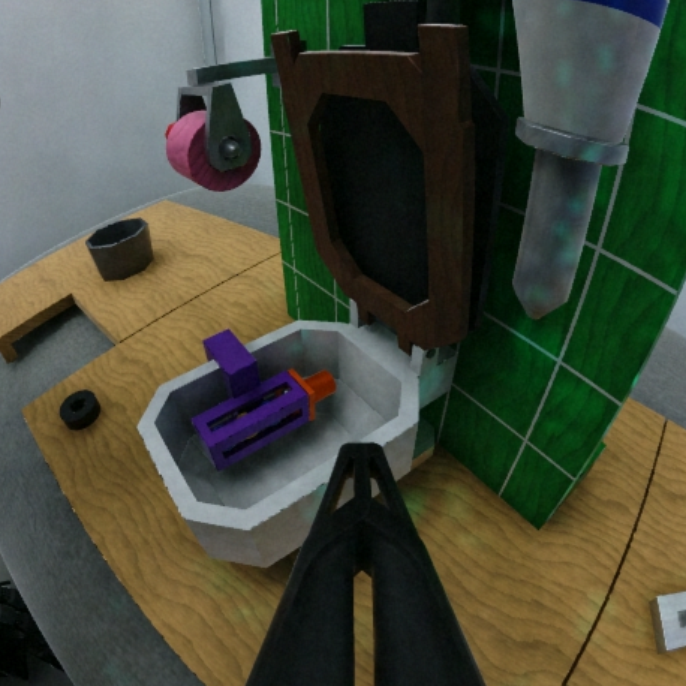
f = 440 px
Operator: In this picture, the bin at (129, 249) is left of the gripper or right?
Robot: Left
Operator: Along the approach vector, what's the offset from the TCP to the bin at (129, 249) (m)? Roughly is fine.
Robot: 0.24 meters
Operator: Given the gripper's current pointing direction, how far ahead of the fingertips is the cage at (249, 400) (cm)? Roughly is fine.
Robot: 6 centimeters
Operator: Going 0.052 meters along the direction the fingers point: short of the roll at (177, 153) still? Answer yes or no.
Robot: Yes
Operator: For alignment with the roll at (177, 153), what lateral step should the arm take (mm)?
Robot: Left 72 millimeters
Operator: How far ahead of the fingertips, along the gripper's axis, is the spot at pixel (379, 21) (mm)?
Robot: 45 millimeters
